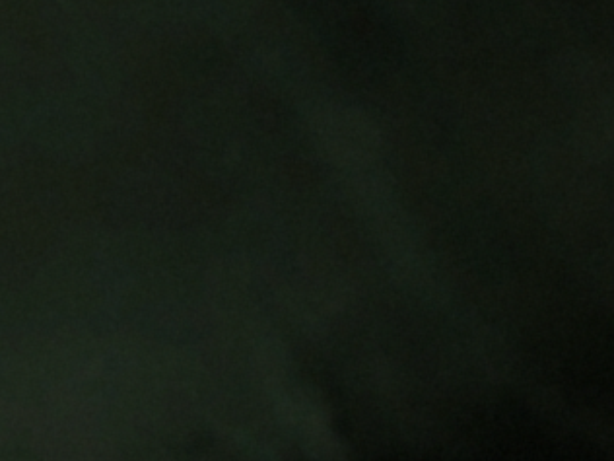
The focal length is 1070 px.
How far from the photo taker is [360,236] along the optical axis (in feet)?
0.434

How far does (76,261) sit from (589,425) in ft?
0.221

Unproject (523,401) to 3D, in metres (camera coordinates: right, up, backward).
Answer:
(0.027, -0.022, -0.134)

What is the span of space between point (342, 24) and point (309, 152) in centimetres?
1.6

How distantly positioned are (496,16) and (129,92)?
0.146 ft

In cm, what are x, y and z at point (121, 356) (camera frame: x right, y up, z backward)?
(-2.3, -1.6, -13.8)

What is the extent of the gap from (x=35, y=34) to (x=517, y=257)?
6.3 centimetres

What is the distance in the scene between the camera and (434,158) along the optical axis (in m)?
0.130

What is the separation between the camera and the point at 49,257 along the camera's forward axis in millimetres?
136

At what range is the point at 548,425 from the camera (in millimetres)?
134

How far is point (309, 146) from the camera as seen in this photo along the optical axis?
0.430 feet

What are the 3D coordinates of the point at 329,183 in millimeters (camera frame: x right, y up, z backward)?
(3, 6, -132)

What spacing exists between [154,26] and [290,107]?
18 mm

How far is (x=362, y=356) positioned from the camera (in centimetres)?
13.5

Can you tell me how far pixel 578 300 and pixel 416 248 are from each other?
2.1 cm

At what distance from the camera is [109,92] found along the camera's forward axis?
0.434ft

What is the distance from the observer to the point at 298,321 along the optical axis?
0.135 metres

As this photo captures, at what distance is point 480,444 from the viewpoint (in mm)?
135
